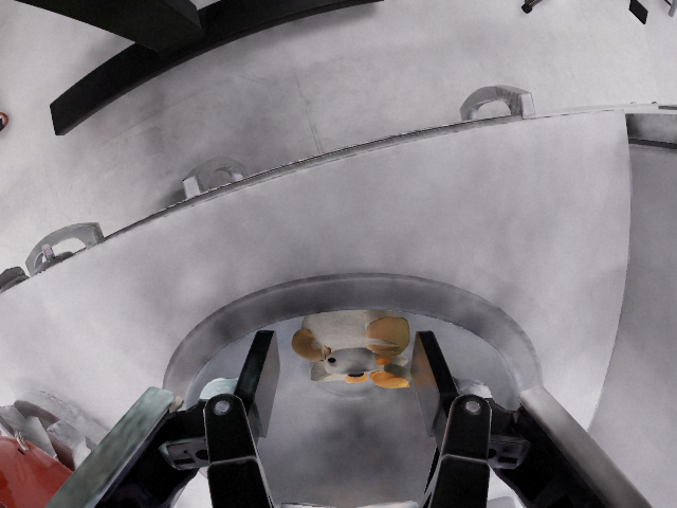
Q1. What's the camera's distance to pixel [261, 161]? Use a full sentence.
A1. Relative to the camera, pixel [261, 161] sits at a depth of 49 cm.

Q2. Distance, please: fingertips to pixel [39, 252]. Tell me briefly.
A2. The distance from the fingertips to pixel [39, 252] is 30 cm.

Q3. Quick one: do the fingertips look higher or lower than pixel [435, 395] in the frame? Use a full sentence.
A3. In the frame, the fingertips appear higher than pixel [435, 395].

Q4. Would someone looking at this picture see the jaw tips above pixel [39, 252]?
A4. No.

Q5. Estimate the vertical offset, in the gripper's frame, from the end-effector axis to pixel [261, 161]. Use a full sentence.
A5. In the gripper's frame, pixel [261, 161]'s up/down displacement from the approach line is 4 cm up.

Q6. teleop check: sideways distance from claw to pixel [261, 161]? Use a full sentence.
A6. The lateral move that lines the hand up with pixel [261, 161] is 13 cm to the left.

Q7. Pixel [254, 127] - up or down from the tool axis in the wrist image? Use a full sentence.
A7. To aim directly at pixel [254, 127], the end effector must shift, in its own camera frame, up.

